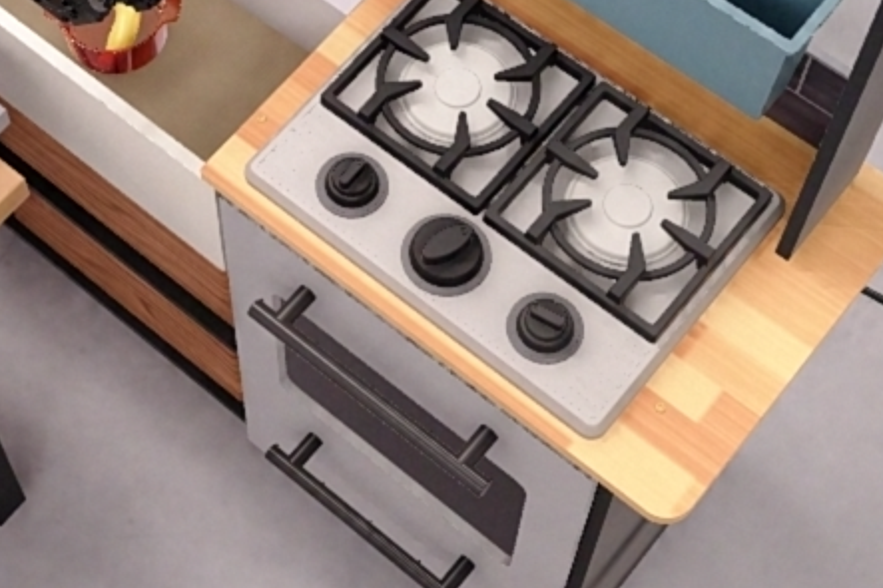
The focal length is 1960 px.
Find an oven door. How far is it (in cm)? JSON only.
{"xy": [325, 425], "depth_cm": 155.8}
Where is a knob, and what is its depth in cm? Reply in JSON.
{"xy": [349, 192], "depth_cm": 129.5}
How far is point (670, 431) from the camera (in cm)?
122.1
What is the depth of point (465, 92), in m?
1.334
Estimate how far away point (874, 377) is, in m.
1.776
